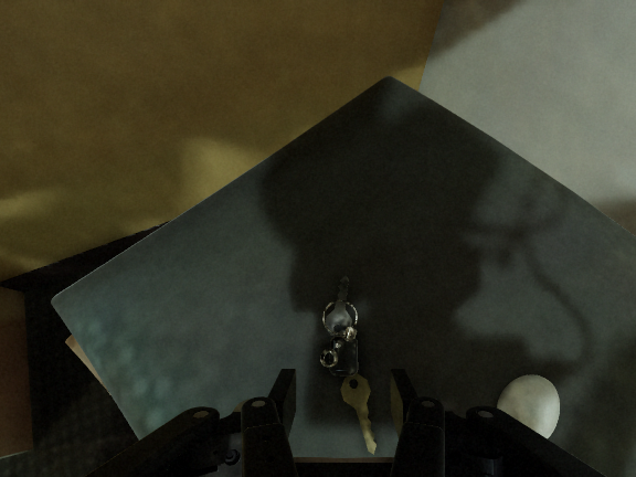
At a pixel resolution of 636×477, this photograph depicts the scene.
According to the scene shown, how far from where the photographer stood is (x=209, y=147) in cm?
71.2

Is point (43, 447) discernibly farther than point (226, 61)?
Yes

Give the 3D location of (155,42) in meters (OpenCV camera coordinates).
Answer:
(-0.241, -0.294, 0.493)

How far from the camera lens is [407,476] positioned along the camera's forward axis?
0.071 m

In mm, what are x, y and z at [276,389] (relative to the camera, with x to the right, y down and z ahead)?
(-17, 64, 136)

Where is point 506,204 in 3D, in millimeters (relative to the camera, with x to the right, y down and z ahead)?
(160, -29, 259)

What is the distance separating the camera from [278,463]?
7.8 centimetres

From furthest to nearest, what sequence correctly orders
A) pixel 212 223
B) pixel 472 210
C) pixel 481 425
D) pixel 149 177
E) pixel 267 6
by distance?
1. pixel 149 177
2. pixel 267 6
3. pixel 212 223
4. pixel 472 210
5. pixel 481 425

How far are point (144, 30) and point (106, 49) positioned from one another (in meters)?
0.061

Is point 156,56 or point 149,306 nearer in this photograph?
point 149,306

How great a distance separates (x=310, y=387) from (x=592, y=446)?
0.599 feet

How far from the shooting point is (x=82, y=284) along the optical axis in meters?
0.303

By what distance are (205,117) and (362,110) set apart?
1.333 feet

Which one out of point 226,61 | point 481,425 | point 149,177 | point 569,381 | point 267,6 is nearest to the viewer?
point 481,425

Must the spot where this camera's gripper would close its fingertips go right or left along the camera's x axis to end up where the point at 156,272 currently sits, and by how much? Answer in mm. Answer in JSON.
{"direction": "left", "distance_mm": 150}

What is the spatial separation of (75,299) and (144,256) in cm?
6.7

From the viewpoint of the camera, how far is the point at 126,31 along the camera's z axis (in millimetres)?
468

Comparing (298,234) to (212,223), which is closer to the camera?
(298,234)

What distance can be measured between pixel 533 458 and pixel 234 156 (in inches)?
30.32

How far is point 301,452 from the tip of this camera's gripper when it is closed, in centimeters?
7.2

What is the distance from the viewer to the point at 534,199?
26.0 centimetres

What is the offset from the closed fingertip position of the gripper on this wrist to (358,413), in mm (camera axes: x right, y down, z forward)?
(13, 35, 40)

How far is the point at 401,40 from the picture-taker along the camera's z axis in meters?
0.648

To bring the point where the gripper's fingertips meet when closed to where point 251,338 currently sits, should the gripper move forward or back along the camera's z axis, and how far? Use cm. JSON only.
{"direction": "forward", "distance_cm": 7.3}

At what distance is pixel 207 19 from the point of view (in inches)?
19.28

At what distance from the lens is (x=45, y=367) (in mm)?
839

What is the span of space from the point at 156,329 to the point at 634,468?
0.339m
